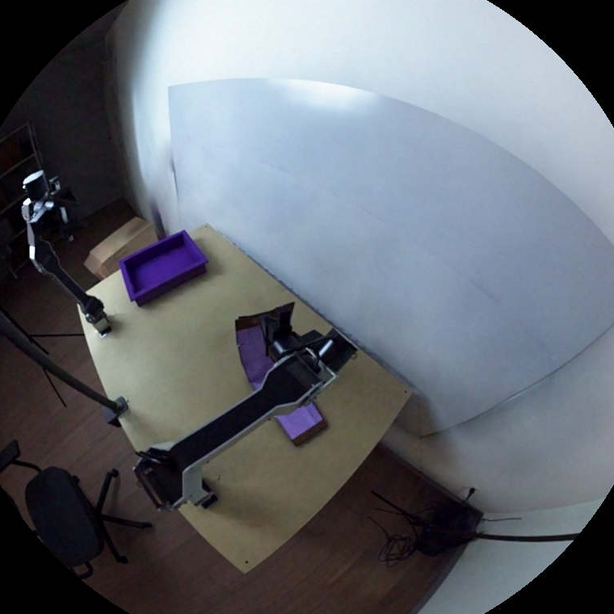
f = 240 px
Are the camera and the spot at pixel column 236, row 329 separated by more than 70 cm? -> no
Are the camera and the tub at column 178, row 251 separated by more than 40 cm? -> yes
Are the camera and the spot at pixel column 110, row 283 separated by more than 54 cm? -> yes
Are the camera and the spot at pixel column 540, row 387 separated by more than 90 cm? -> no
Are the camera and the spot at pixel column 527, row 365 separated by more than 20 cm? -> yes
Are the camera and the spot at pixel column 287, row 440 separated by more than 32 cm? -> yes
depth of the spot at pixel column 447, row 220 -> Close to 43.1 cm.
